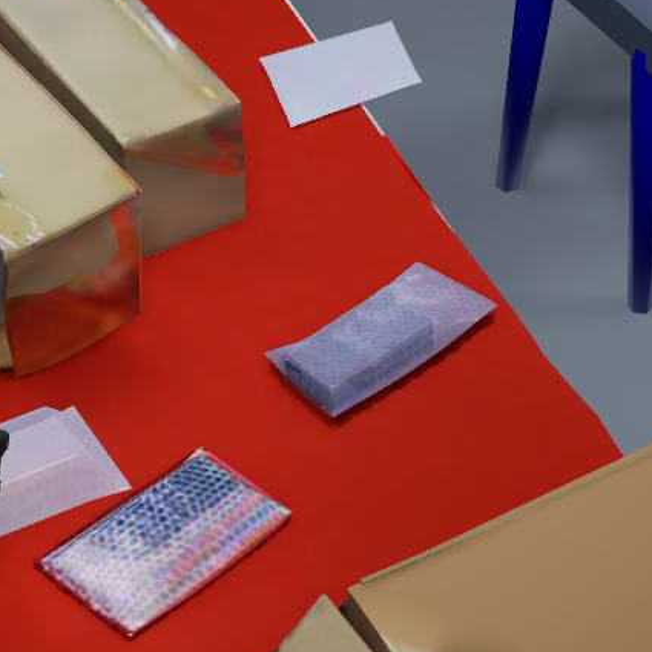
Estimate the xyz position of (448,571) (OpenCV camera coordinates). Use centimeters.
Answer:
(11.5, 23.1, 409.3)

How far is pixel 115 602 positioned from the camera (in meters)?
4.427

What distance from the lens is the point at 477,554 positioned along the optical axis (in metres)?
4.108

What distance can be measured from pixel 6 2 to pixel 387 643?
114.8 cm

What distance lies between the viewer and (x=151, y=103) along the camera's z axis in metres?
4.750

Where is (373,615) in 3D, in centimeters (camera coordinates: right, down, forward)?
(4.4, 27.0, 405.4)

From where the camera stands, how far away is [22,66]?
15.722ft

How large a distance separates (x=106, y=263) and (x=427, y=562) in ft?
2.391

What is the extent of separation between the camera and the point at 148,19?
15.919 ft

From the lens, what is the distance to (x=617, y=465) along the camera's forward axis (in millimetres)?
4189

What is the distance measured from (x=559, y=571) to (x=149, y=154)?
866 mm

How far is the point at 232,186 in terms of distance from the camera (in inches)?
189.87

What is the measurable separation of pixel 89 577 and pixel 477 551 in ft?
1.685

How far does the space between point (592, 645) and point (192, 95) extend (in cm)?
99.6

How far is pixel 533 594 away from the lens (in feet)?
13.353

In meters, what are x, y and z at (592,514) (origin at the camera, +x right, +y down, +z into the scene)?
(0.254, 0.179, 4.143)

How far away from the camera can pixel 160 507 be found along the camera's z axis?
4497mm
